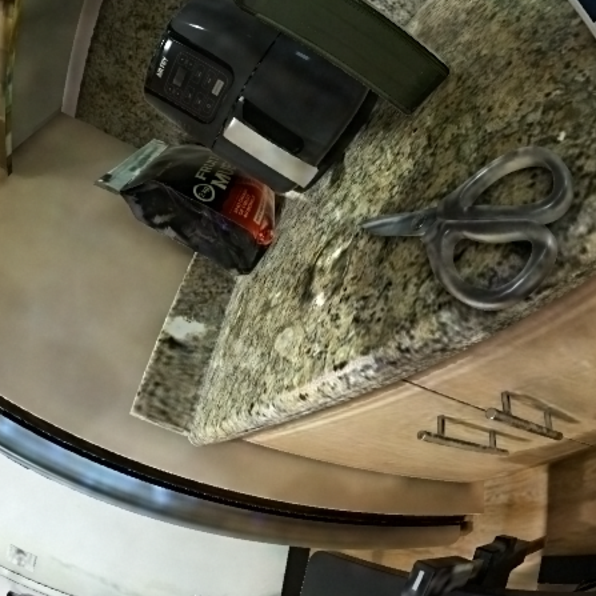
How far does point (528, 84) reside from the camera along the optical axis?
16.8 centimetres

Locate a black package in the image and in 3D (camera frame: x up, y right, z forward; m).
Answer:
(240, 206), at (0.164, -0.103, 0.605)

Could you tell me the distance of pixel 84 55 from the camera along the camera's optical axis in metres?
0.567

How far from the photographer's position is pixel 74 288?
1.828 feet

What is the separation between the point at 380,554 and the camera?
107.9 centimetres

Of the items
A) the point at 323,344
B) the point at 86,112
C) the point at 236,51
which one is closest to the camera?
the point at 323,344

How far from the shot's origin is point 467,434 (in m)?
0.446

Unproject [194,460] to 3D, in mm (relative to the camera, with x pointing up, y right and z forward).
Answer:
(-285, -178, 544)

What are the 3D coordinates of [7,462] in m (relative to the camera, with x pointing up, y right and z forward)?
(-0.672, -1.118, 0.921)

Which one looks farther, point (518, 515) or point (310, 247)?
point (518, 515)

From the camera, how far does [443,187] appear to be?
0.739 feet

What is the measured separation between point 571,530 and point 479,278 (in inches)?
38.37

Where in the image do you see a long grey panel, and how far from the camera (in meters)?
[60, 467], 0.434 meters

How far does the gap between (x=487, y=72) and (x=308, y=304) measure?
27.7 cm

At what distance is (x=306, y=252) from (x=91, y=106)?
28.86 inches

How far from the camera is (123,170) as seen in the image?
59.1 cm

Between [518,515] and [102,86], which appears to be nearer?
[102,86]

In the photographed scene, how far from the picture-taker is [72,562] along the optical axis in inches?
34.55

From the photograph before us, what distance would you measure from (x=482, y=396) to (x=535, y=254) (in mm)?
264

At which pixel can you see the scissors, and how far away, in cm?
(440, 234), 19.0 cm

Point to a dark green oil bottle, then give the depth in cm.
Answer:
[287, 4], 24.0 cm
